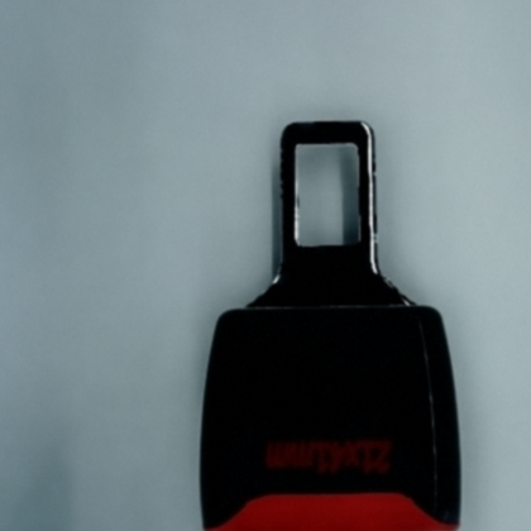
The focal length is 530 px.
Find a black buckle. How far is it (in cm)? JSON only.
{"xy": [324, 425], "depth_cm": 9.6}
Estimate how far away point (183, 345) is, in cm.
12.7
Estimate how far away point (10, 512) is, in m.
0.123
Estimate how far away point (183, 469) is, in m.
0.124
